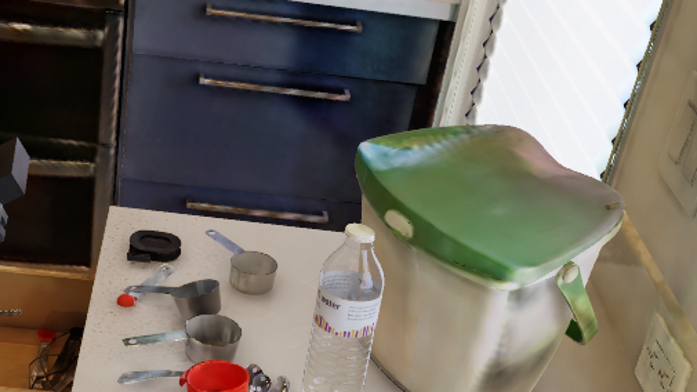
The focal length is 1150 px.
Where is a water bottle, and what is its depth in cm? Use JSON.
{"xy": [340, 381], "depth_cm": 116.0}
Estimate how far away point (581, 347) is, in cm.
136.6
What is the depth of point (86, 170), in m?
2.557
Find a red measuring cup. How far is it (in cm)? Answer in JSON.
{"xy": [216, 373], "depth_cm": 118.4}
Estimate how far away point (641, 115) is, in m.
1.433
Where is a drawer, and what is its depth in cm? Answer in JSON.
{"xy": [209, 124], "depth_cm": 261.3}
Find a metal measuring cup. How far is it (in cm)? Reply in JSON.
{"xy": [203, 347], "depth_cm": 120.5}
